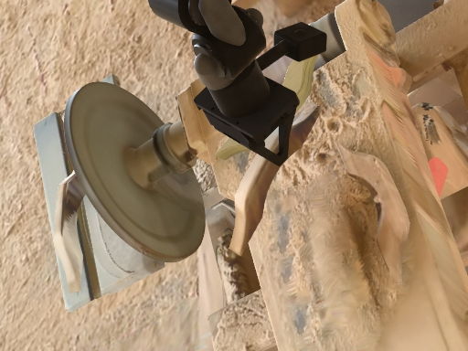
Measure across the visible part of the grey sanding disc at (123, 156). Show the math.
Actual size ≈ 25.7 cm
Opposite edges: (80, 88), (187, 257)
Apparent size = √((187 - 80)² + (257 - 88)²) = 200 px
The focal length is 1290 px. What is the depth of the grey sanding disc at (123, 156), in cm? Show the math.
Distance = focal length · actual size / apparent size = 1290 · 25.7 / 200 = 165.8 cm
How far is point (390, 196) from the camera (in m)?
1.367
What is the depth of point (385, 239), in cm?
135.5
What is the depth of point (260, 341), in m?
1.697
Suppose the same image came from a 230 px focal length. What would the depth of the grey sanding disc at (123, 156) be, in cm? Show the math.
Distance = focal length · actual size / apparent size = 230 · 25.7 / 200 = 29.6 cm
